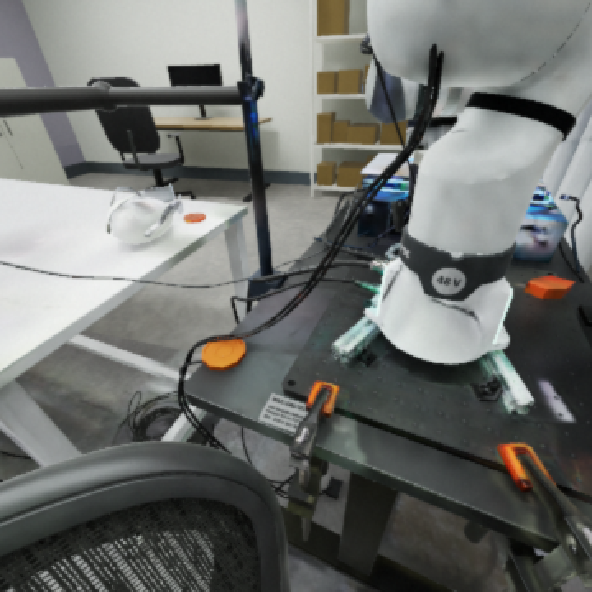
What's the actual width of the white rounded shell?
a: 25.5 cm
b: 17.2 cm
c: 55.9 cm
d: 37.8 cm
b
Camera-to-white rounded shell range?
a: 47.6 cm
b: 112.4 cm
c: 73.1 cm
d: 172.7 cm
c
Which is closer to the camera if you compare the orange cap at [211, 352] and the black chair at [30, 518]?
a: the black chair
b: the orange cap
a
